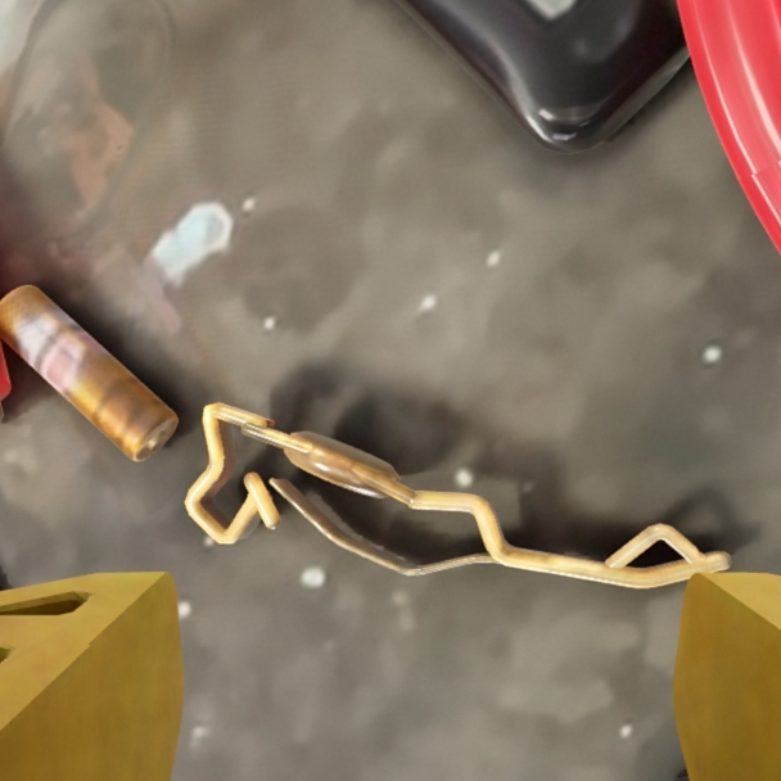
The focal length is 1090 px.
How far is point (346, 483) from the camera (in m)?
0.218
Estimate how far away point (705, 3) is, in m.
0.182
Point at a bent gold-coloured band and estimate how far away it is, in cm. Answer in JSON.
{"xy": [330, 457], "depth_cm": 21.7}
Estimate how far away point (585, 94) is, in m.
0.216
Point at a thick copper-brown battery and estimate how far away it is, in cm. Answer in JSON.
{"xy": [135, 425], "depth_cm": 23.9}
